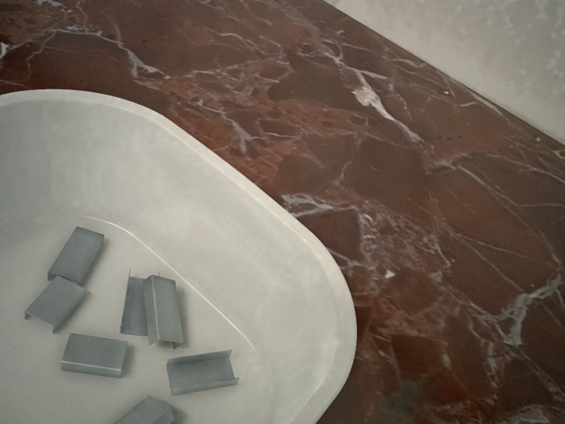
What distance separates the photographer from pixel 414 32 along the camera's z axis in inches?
20.35

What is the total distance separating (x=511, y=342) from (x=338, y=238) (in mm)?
103

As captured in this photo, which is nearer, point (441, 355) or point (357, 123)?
point (441, 355)

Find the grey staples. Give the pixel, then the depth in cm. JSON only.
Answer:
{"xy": [167, 328], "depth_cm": 22.4}

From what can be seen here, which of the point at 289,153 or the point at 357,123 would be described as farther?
the point at 357,123

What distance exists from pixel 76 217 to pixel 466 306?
0.201m

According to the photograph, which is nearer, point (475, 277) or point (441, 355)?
point (441, 355)

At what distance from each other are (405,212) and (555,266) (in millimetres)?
98

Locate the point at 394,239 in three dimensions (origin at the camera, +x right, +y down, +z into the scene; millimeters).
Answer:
(63, 15, 317)

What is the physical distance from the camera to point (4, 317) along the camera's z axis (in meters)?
0.219

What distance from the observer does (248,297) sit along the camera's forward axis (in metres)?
0.238

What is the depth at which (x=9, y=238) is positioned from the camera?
24.2 centimetres

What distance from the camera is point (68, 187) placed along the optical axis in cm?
25.1

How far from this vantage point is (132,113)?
0.227 meters

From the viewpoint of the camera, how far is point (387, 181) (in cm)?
35.2

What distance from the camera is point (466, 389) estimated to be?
26.1 centimetres

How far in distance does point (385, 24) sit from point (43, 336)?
16.83 inches

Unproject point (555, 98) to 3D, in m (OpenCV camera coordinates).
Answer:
(0.231, -0.096, 0.476)
